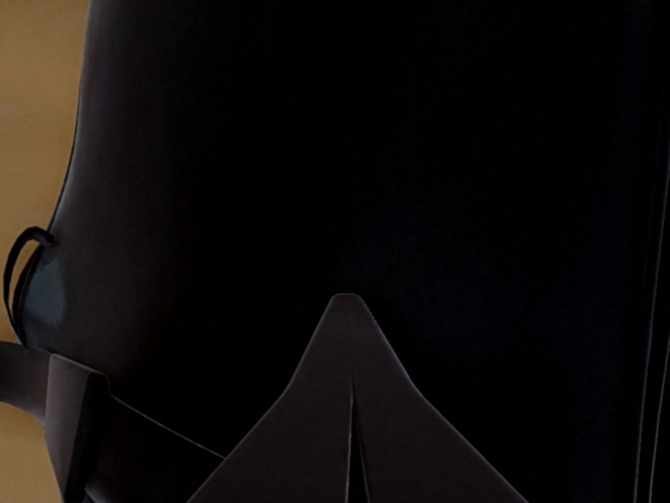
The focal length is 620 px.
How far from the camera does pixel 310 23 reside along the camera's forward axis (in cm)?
12.6

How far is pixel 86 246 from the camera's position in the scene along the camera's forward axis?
187 mm

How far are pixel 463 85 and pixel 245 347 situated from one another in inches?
2.57

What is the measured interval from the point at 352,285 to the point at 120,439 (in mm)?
63

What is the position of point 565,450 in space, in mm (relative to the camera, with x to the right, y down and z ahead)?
(33, 29, 90)

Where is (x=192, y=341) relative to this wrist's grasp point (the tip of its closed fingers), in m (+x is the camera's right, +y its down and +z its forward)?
(-0.033, 0.007, 0.027)

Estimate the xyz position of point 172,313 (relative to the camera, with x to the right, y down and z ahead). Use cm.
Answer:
(-3.7, 1.4, 14.2)

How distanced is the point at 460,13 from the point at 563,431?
6.7 cm

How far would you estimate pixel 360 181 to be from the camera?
0.371ft

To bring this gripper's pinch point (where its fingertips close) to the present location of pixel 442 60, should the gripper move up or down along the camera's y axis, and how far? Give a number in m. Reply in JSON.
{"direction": "up", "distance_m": 0.044}

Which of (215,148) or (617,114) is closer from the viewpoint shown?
(617,114)

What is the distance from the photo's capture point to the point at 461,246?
0.097 m

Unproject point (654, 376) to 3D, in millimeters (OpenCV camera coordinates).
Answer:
(49, 19, 95)

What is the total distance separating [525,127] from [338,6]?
0.169ft

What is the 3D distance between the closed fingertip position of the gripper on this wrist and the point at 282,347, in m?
0.018

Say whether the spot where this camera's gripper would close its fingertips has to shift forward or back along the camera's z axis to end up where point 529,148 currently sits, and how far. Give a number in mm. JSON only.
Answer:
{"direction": "back", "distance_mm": 18}

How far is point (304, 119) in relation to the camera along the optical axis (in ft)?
0.408

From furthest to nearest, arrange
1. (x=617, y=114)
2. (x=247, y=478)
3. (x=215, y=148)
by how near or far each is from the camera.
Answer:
(x=215, y=148)
(x=617, y=114)
(x=247, y=478)

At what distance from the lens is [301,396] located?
0.070 metres

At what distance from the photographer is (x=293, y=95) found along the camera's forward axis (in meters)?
0.127

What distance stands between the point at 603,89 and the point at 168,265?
0.100 metres

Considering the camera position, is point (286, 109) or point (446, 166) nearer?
point (446, 166)

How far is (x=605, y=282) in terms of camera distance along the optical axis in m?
0.090

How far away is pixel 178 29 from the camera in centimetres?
15.5

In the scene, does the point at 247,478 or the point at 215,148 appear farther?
the point at 215,148

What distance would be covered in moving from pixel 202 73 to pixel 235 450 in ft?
0.351

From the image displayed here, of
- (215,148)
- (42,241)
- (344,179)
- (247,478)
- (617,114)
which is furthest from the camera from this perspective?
(42,241)
